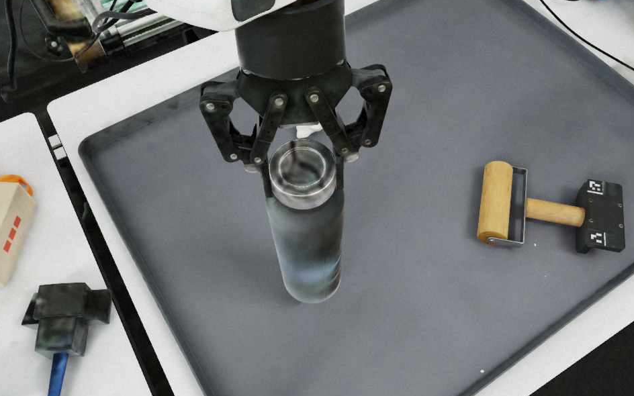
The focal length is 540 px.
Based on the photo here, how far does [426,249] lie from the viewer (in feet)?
2.452

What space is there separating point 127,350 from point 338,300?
10.98 inches

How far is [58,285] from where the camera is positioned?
27.00 inches

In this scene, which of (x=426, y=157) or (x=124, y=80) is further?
(x=124, y=80)

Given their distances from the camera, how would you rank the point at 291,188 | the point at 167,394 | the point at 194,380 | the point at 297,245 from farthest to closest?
the point at 167,394 > the point at 194,380 > the point at 297,245 > the point at 291,188

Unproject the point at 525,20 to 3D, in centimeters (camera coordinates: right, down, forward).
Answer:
(37.7, -32.1, 98.0)

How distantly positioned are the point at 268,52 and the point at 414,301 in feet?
1.516

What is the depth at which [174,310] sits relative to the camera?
705 mm

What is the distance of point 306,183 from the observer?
43.4 cm

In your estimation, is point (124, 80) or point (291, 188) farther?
point (124, 80)

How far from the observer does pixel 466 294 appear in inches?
28.05

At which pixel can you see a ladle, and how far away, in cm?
[58, 313], 66.7 cm

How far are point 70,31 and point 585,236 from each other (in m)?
0.943

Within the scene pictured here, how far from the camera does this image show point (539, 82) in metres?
0.903

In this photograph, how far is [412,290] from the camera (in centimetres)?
71.7

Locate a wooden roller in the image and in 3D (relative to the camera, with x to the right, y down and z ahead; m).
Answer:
(596, 201), at (0.379, 0.005, 0.736)

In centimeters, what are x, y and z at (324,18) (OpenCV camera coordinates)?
(0.5, -11.1, 33.2)

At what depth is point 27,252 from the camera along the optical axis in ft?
2.502

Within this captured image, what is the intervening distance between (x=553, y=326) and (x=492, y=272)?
0.320 feet
